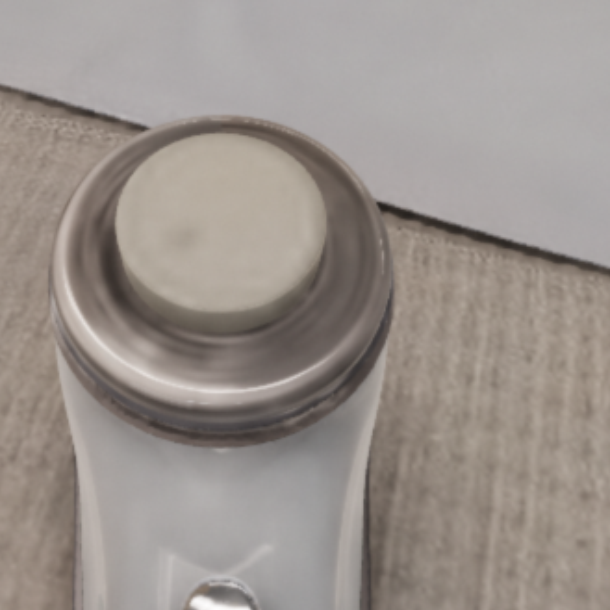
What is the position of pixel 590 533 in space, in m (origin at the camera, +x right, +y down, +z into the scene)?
(0.069, 0.055, 0.198)

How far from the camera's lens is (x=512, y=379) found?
214 mm

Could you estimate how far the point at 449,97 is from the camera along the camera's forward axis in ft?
0.822

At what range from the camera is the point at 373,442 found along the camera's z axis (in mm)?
202

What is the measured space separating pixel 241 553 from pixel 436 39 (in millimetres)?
211

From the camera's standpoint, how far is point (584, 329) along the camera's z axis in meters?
0.222

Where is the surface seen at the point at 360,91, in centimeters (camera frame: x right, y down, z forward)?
(1.8, -7.5, 24.8)

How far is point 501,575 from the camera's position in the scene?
0.192 metres

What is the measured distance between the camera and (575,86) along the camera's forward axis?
257 mm

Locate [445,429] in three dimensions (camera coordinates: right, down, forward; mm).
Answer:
(36, 32, 206)

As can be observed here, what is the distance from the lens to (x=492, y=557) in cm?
19.3

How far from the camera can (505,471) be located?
20.3 centimetres

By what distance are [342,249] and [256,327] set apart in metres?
0.018

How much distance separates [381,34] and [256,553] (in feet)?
0.679

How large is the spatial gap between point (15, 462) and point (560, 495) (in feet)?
0.463

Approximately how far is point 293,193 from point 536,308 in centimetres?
13.8

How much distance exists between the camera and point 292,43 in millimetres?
256
